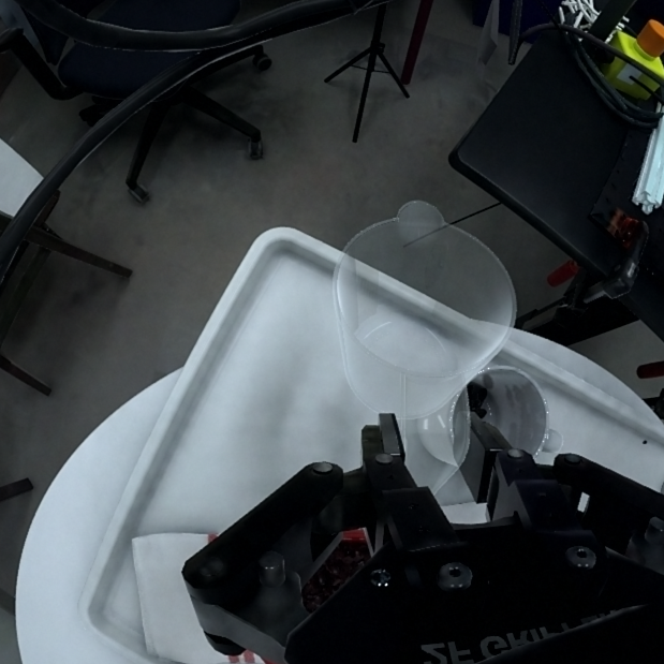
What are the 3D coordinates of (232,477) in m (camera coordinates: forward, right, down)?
(0.350, -0.090, 0.130)

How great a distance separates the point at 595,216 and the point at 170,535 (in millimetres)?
503

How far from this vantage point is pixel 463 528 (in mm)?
89

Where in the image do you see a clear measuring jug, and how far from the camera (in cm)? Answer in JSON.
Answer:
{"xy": [416, 263], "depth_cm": 21.7}

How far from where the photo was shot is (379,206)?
120.4cm

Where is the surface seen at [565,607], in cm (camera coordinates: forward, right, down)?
(5.9, 4.4, 5.4)

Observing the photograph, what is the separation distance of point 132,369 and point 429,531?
116.0cm

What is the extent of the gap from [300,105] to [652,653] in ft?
4.880

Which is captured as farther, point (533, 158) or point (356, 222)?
point (356, 222)

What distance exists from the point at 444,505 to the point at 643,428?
0.237m

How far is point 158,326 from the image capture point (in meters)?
1.107

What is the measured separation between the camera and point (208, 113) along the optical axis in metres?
1.107

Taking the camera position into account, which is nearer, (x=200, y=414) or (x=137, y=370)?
(x=200, y=414)

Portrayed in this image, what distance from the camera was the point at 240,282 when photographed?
1.175 ft

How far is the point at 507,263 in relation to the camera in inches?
46.75

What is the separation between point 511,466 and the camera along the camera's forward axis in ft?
0.373

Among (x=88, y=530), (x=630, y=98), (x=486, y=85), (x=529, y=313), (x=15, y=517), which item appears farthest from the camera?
(x=486, y=85)

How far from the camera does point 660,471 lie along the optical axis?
36.2 cm
